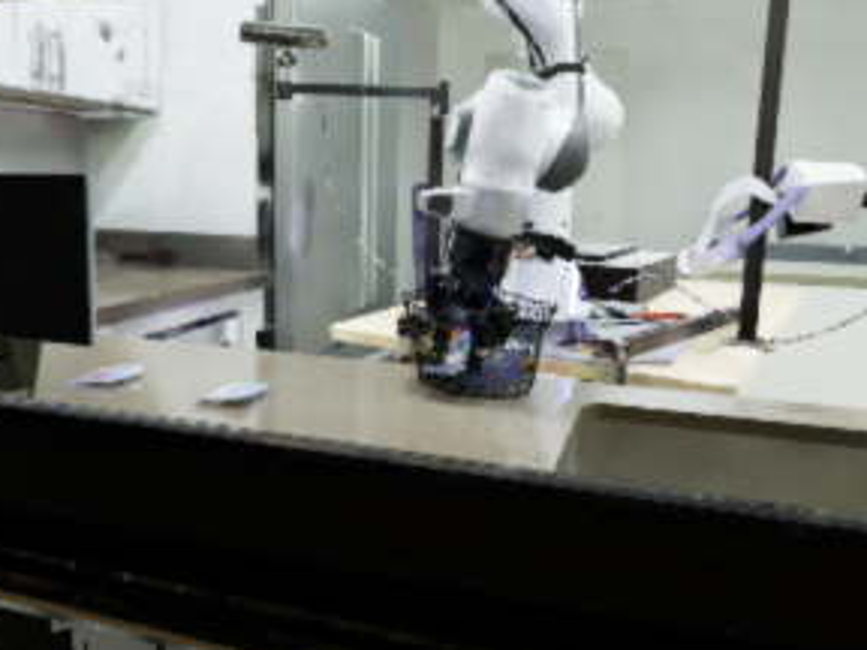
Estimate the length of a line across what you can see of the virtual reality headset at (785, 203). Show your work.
Real size ≈ 29.5 cm
Edges: (699, 235), (866, 175)
Size in the image = √((866 − 699)² + (235 − 175)²) = 177 px
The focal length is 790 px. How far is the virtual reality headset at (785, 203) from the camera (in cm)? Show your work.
Depth = focal length × real size ÷ size in the image = 790 × 29.5 ÷ 177 = 131.7 cm
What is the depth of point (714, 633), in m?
0.37
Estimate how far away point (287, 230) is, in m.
2.18
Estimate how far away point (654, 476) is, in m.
0.91
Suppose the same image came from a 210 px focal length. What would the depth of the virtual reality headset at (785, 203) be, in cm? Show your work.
Depth = focal length × real size ÷ size in the image = 210 × 29.5 ÷ 177 = 35.0 cm
